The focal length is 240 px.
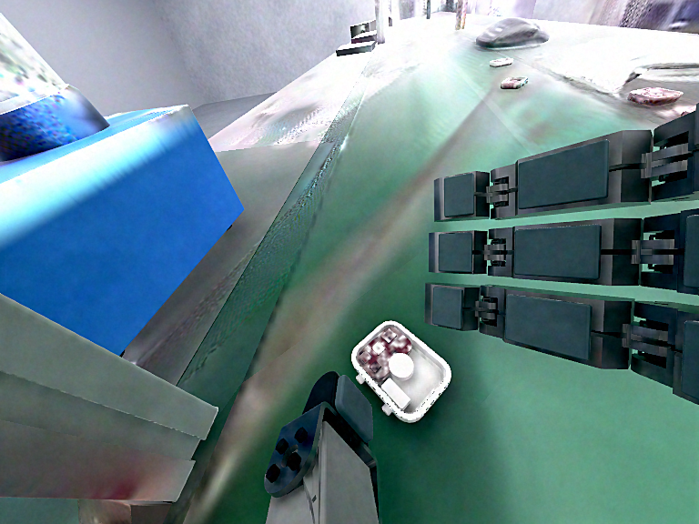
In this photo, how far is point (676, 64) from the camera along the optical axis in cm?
43.6

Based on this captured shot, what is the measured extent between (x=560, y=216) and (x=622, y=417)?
0.562 ft

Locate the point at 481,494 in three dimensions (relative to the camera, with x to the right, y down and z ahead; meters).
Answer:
(0.060, 0.106, 0.111)

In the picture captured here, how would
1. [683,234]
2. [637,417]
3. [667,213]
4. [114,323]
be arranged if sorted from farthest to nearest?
[667,213] → [114,323] → [637,417] → [683,234]

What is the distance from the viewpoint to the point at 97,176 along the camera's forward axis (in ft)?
0.514

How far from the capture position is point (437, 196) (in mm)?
144

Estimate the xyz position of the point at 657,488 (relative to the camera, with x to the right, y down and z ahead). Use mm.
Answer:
(131, 96, 104)

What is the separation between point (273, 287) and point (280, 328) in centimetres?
4.2

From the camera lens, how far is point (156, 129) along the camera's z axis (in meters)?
0.191

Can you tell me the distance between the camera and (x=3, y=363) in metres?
0.070

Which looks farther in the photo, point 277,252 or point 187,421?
point 277,252

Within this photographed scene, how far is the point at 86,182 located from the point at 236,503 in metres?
0.203

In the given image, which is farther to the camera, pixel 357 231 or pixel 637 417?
pixel 357 231

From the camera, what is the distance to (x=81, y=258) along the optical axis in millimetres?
150

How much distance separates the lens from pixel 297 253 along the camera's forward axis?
251mm

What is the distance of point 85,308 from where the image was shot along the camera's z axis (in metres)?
0.153

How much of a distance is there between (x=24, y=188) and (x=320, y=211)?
0.221m
